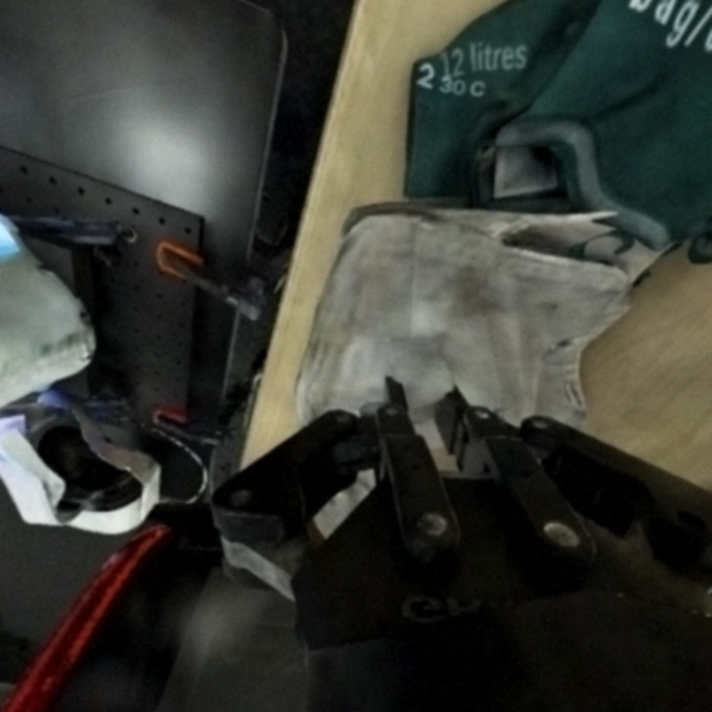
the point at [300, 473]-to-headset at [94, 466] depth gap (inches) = 14.2
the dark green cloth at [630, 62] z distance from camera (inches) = 5.8
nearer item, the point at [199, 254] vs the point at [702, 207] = point at [702, 207]
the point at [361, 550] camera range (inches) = 2.6
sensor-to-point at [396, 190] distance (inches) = 8.6
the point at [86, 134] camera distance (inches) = 12.2
